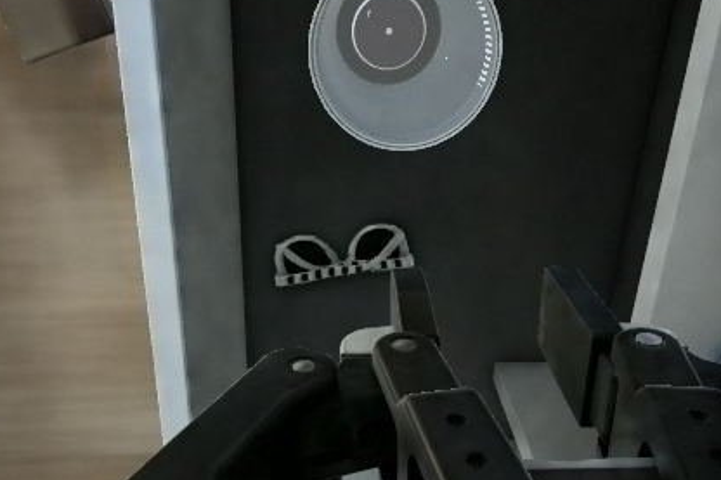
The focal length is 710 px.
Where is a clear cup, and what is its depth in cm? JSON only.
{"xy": [439, 49], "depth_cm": 54.6}
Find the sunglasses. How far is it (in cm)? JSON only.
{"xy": [307, 253], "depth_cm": 61.9}
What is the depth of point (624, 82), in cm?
56.9
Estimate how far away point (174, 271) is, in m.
0.361
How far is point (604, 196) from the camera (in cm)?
61.2
